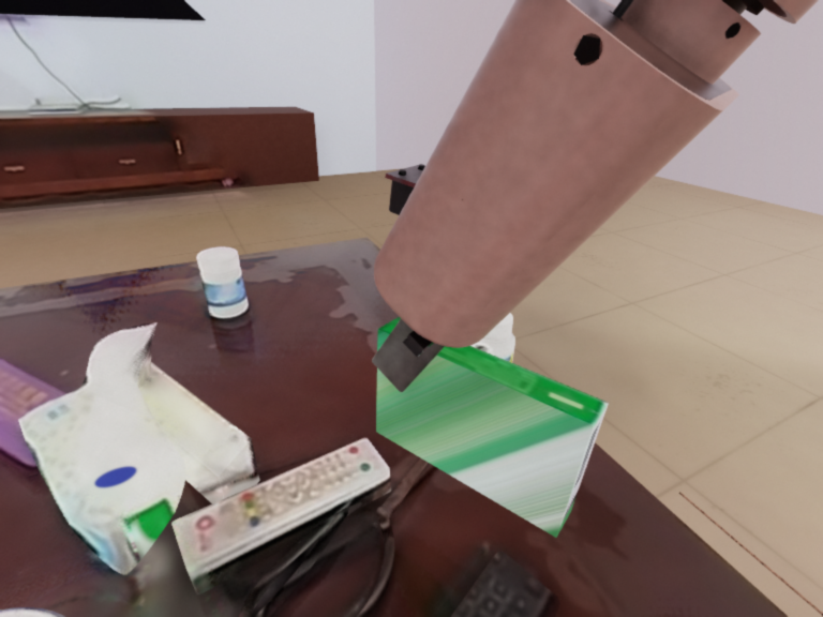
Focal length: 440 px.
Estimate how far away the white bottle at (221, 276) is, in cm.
50.5
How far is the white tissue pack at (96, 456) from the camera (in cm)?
27.5
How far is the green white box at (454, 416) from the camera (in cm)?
24.4
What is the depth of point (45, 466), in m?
0.283
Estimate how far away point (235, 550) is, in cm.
25.3
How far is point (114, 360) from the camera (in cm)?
30.6
